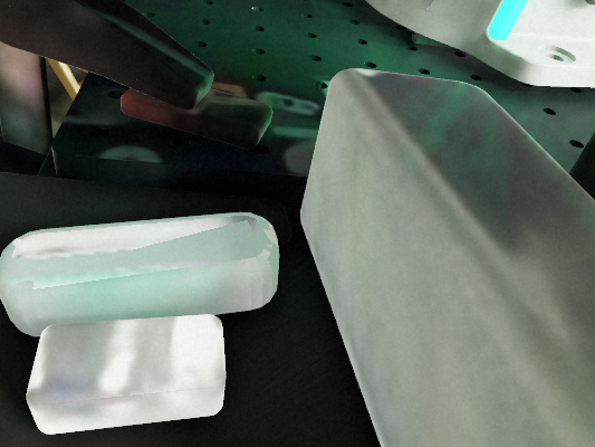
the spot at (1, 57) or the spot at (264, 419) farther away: The spot at (1, 57).
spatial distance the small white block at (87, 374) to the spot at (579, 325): 8.7 cm.
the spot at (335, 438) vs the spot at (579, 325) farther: The spot at (335, 438).
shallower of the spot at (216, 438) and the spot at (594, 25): The spot at (216, 438).
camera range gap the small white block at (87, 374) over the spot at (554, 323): 2.0 cm.
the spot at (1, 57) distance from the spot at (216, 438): 15.5 cm.
